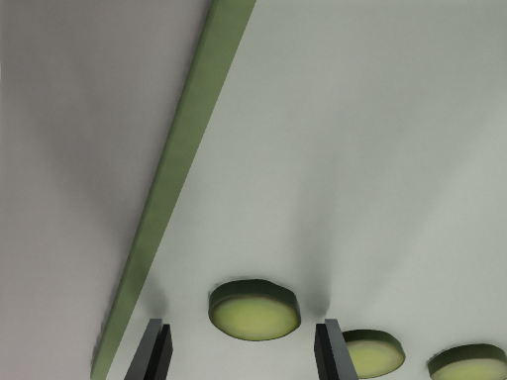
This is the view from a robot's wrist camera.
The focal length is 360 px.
**what correction lines the end effector up with the point at (403,303)? horizontal and vertical
Use inches. Answer in a sentence.**
Correction is 2.2 inches right and 0.3 inches up.

**What depth would a depth sensor at the camera report for the point at (403,303)? Use inches. Tell me briefly.**
4.9 inches or so.

**how far ahead along the gripper direction is the point at (448,324)
Use inches. Tell me briefly.**
Around 0.4 inches to go.

**From this vantage point, how far off is the point at (413,305)? Use inches. Answer in a sentence.**
It's 4.9 inches away.

